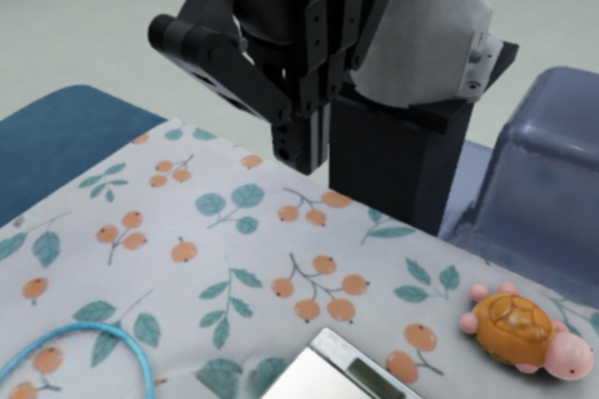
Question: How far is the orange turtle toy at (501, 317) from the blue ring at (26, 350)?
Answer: 35.8 centimetres

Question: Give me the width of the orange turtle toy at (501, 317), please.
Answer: 4.6 centimetres

